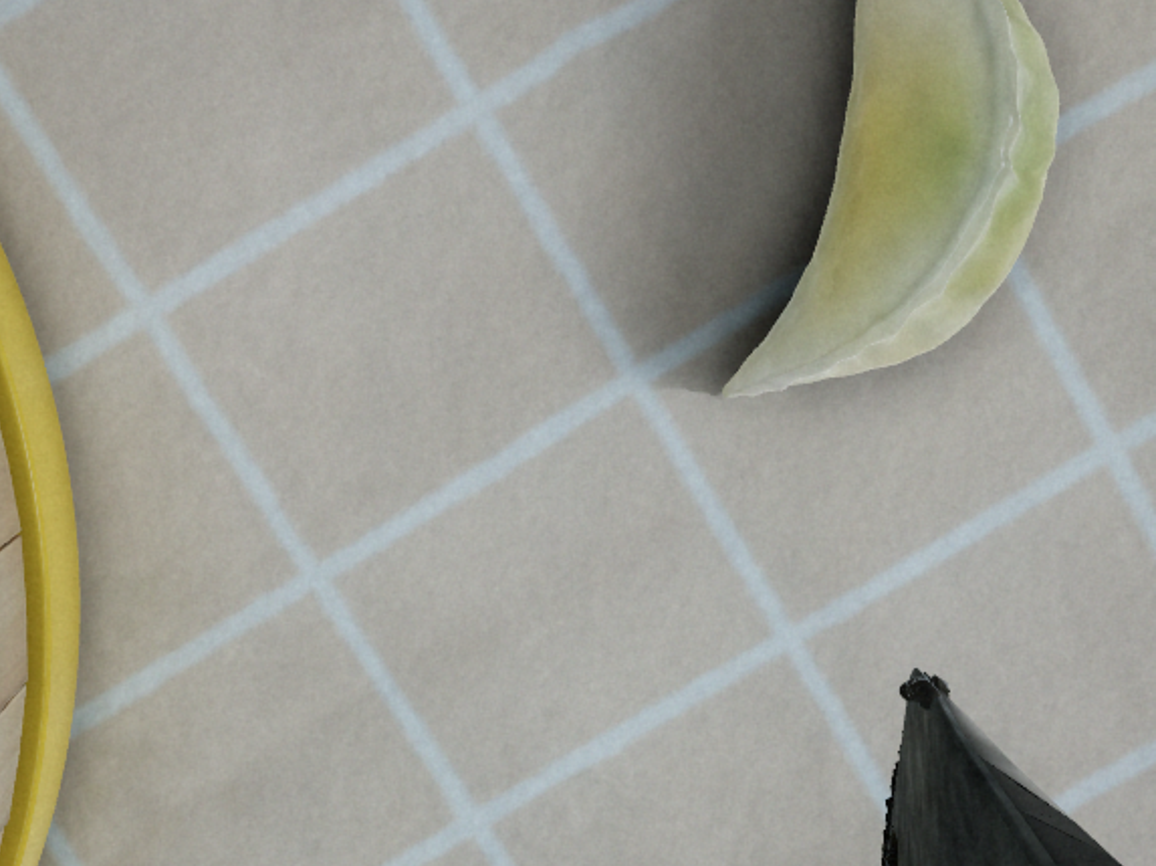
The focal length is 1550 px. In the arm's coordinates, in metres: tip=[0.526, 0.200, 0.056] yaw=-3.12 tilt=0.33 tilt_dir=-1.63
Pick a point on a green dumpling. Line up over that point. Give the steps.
Green dumpling: at (955, 217)
Where the gripper would land: (432, 540)
Gap right in the picture ≈ 0.056 m
Gap up in the picture ≈ 0.041 m
Picture right, in the arm's axes = (cos(yaw), sin(yaw)) = (cos(-3.12), sin(-3.12)) = (-1.000, -0.022)
Picture up, in the arm's axes = (-sin(yaw), cos(yaw)) = (0.022, -1.000)
Move = gap right × picture right + gap up × picture up = 0.056 × (-1.000, -0.022) + 0.041 × (0.022, -1.000) = (-0.055, -0.042) m
Goal = tip + move = (0.526, 0.200) + (-0.055, -0.042) = (0.471, 0.158) m
Distance to move = √((-0.055)² + (-0.042)²) = 0.069 m
Lined up already (within 0.02 m)? 0.069 ≥ 0.02, so no
